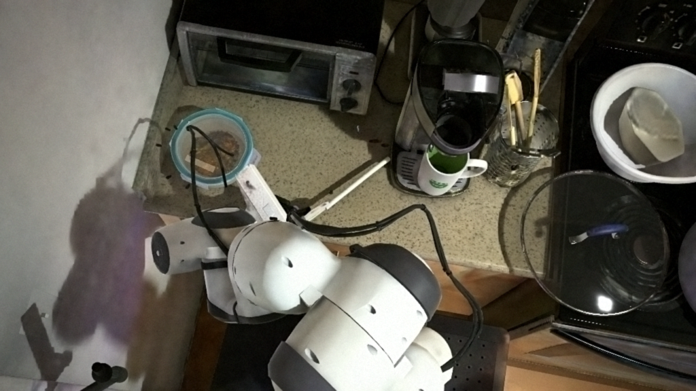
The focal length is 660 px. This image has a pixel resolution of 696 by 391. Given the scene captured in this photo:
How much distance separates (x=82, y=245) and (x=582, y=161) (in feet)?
3.29

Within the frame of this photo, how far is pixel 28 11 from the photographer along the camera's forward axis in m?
0.80

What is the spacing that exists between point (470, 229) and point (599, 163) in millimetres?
311

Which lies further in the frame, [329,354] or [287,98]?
[287,98]

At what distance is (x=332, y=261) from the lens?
746 millimetres

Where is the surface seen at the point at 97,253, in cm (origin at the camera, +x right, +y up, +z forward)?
(-44.4, -10.3, 117.3)

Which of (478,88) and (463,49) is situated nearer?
(478,88)

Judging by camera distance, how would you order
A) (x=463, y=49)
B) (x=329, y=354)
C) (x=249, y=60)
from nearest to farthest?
(x=329, y=354) → (x=463, y=49) → (x=249, y=60)

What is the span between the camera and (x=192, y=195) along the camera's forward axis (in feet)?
4.58

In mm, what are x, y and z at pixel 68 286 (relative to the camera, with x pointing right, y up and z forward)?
(-452, -147, 1072)

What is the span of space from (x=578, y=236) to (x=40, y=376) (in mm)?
995

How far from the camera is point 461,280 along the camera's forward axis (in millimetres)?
1659

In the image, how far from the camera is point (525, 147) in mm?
1340

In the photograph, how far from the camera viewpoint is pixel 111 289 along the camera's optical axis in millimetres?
1279

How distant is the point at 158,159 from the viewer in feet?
4.52

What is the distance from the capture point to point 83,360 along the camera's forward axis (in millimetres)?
1200

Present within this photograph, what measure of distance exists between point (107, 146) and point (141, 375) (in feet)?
2.35
